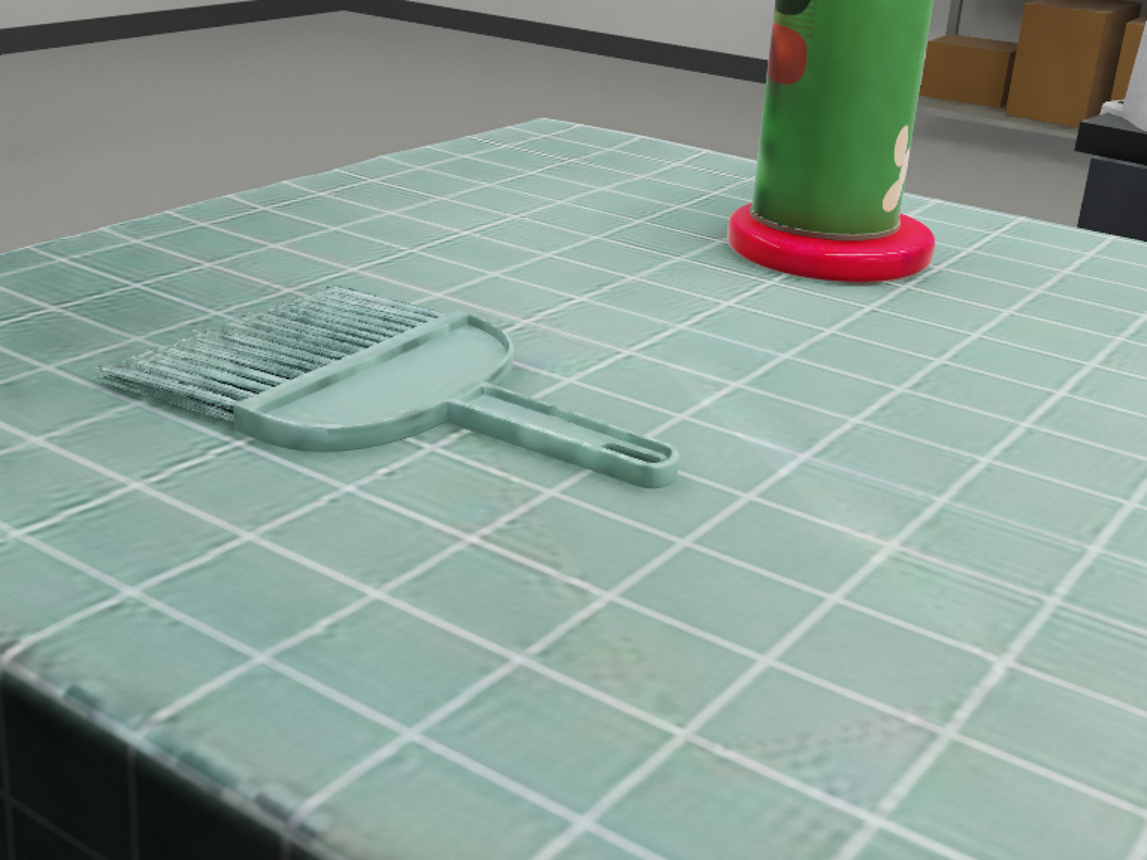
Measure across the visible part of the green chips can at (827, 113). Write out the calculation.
Actual span: about 6.7 cm
Edge pixels: (763, 106), (913, 124)
Apparent span = sqrt((913 - 763)^2 + (124 - 106)^2) = 151 px
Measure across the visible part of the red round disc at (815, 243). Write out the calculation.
Actual span: about 9.4 cm
Edge pixels: (727, 238), (933, 252)
Apparent span = sqrt((933 - 727)^2 + (252 - 238)^2) = 206 px
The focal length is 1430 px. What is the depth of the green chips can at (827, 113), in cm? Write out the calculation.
Depth = focal length * actual span / apparent span = 1430 * 6.7 / 151 = 63.5 cm
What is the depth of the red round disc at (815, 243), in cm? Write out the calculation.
Depth = focal length * actual span / apparent span = 1430 * 9.4 / 206 = 65.3 cm
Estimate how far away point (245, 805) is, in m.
0.302
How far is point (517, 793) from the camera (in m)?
0.306
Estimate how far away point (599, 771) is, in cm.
31.5
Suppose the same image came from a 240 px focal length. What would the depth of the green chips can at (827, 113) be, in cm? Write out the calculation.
Depth = focal length * actual span / apparent span = 240 * 6.7 / 151 = 10.6 cm
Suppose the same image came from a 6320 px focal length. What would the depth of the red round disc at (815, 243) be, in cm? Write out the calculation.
Depth = focal length * actual span / apparent span = 6320 * 9.4 / 206 = 288.4 cm
